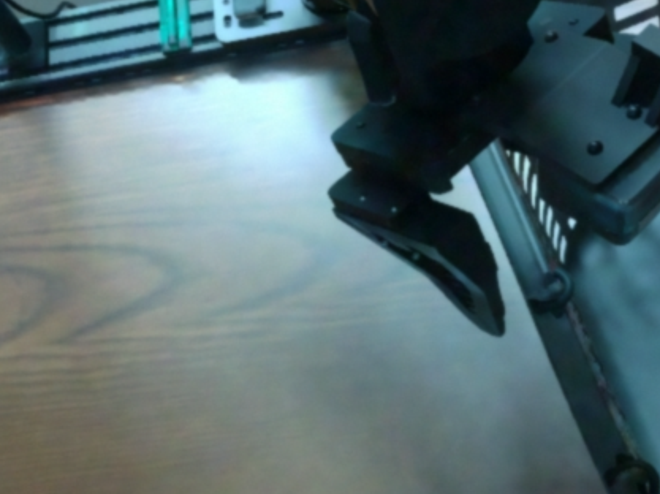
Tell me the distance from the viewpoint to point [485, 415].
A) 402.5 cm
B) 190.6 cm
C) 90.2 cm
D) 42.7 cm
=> C
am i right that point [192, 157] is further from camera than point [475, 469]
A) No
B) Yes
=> B
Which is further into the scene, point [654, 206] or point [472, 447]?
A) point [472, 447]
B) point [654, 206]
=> A
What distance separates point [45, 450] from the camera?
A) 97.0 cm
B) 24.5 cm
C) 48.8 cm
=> A
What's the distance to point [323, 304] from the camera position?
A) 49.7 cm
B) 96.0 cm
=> B
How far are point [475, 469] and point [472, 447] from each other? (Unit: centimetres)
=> 1.5 cm
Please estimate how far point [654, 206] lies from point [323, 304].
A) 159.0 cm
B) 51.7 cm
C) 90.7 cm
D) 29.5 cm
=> B
